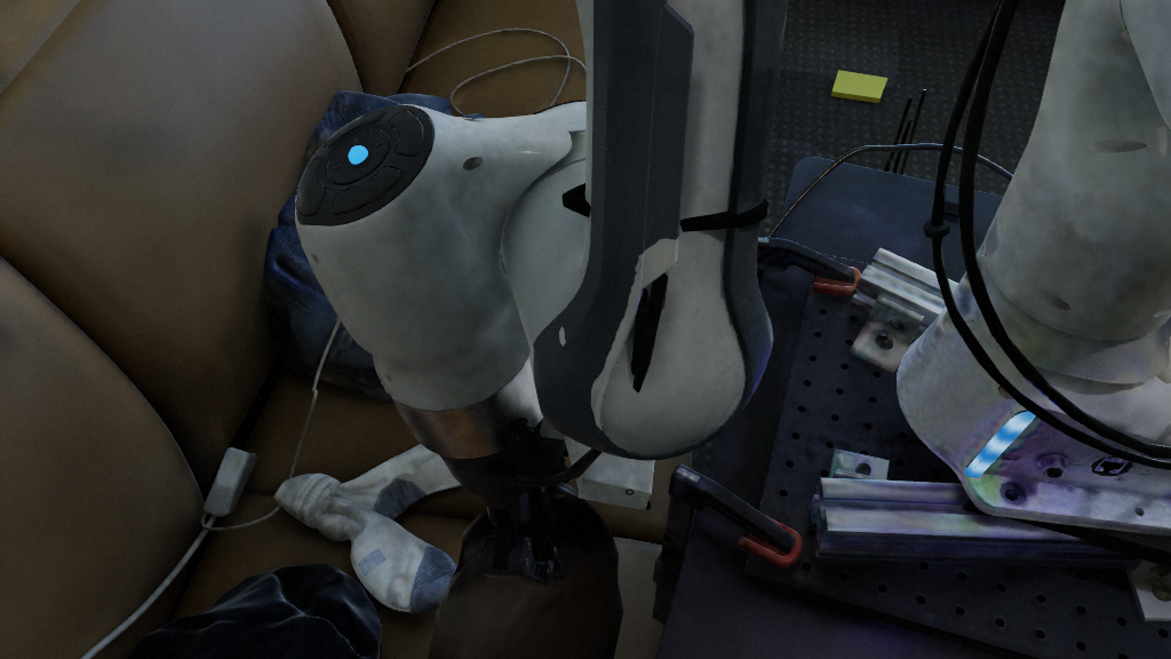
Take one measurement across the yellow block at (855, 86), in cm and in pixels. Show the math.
Real size ≈ 10.4 cm
Edge pixels: (835, 83), (882, 90)
Size in pixels = √((882 − 835)² + (90 − 83)²) = 48 px
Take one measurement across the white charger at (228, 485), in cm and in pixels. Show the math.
Real size ≈ 7.3 cm
Edge pixels: (216, 515), (243, 450)
Size in pixels = √((243 − 216)² + (515 − 450)²) = 70 px
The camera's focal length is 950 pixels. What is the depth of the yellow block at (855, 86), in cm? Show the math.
Depth = focal length × real size / size in pixels = 950 × 10.4 / 48 = 205.8 cm
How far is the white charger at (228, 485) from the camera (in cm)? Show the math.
Depth = focal length × real size / size in pixels = 950 × 7.3 / 70 = 99.1 cm
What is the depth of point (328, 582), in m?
0.896
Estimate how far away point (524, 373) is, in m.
0.484
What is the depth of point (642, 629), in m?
0.925
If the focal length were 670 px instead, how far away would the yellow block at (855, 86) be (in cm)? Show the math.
Depth = focal length × real size / size in pixels = 670 × 10.4 / 48 = 145.2 cm
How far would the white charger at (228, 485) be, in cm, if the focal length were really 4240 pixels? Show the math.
Depth = focal length × real size / size in pixels = 4240 × 7.3 / 70 = 442.2 cm
